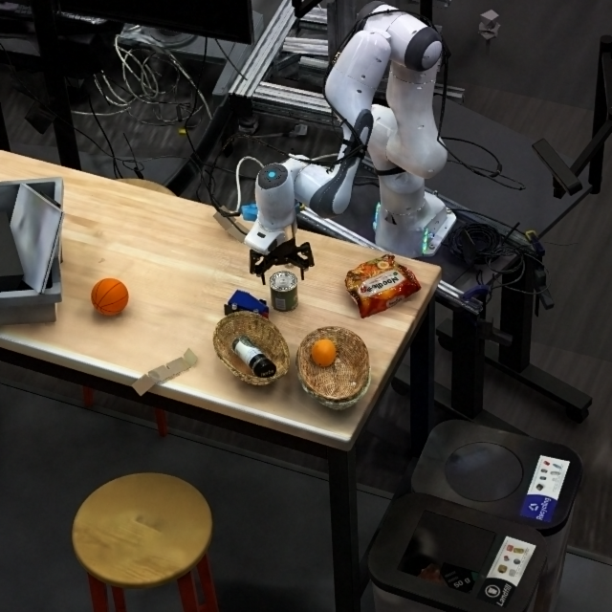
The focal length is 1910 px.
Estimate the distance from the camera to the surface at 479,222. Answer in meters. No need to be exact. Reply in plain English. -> Its depth is about 4.8 m.
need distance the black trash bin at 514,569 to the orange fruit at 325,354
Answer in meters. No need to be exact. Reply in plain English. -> roughly 0.7 m
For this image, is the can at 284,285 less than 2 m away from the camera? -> No.
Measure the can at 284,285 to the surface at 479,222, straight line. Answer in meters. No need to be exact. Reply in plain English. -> Straight line: 0.6 m.
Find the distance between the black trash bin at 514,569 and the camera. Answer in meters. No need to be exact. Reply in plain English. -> Roughly 4.5 m.
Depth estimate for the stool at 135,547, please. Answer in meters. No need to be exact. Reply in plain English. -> It's about 4.4 m away.
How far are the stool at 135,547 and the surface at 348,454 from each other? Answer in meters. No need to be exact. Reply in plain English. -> About 0.6 m.
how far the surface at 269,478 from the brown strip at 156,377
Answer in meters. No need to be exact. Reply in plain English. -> Roughly 1.2 m in a straight line.
